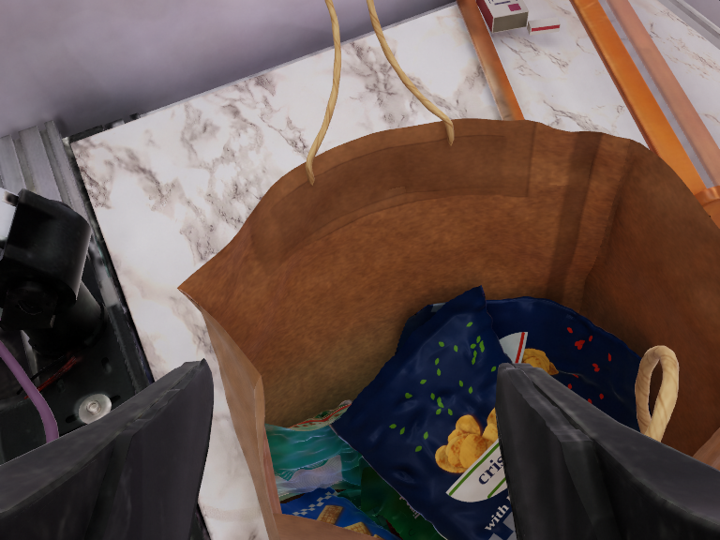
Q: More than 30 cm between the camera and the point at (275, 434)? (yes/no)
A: yes
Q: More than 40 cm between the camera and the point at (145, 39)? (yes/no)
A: yes
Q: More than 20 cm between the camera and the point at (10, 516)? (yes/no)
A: no
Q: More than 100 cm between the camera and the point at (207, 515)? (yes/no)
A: no
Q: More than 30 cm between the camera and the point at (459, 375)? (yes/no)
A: yes
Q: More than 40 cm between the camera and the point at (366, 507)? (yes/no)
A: yes
